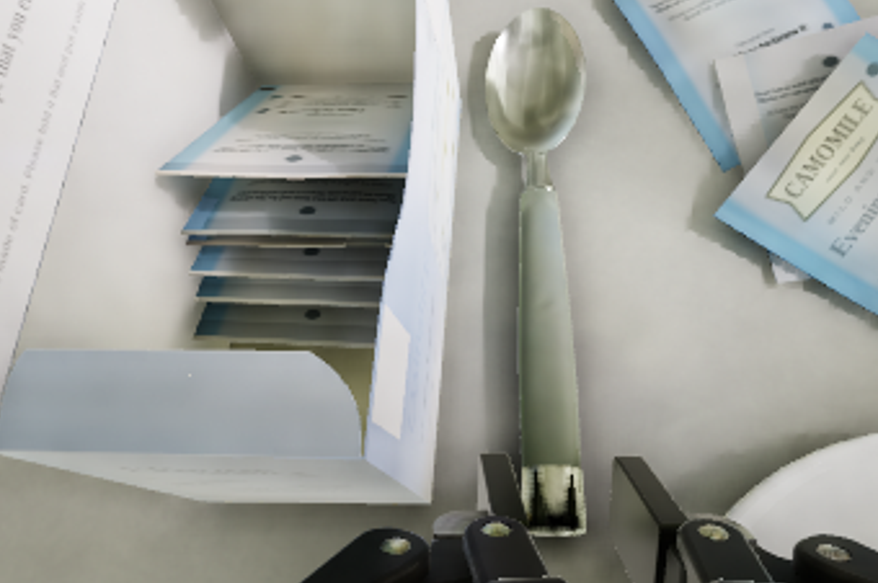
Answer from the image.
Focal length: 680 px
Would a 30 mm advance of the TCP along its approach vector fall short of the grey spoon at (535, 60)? yes
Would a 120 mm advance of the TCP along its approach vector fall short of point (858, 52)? no
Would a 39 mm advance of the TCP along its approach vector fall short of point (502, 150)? yes
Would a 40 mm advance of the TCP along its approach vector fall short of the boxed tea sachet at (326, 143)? no
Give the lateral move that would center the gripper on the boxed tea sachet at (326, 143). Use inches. left 2.3 in
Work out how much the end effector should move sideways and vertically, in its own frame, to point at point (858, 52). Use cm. right 9.2 cm; up 11.2 cm
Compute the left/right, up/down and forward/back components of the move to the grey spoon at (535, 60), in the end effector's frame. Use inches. right 0.1 in; up 4.5 in; forward 3.1 in
